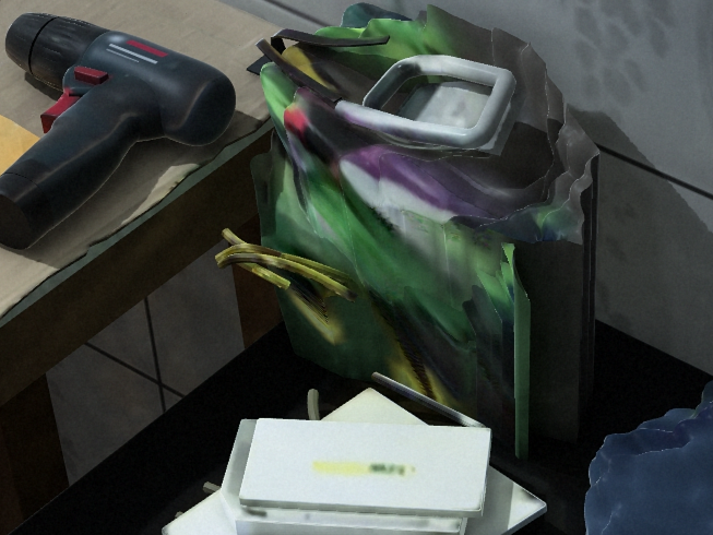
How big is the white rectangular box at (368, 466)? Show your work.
Real size: about 15.4 cm
Opposite edges: (247, 460), (487, 473)
Size in pixels = sqrt((487 - 247)^2 + (473 - 460)^2) = 240 px
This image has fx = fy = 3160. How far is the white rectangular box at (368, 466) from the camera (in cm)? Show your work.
Distance = focal length * real size / size in pixels = 3160 * 15.4 / 240 = 202.8 cm
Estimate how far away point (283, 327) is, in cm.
216.7
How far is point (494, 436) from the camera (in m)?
2.063
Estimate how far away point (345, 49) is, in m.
2.073
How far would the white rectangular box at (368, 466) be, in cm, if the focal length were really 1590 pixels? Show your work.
Distance = focal length * real size / size in pixels = 1590 * 15.4 / 240 = 102.0 cm
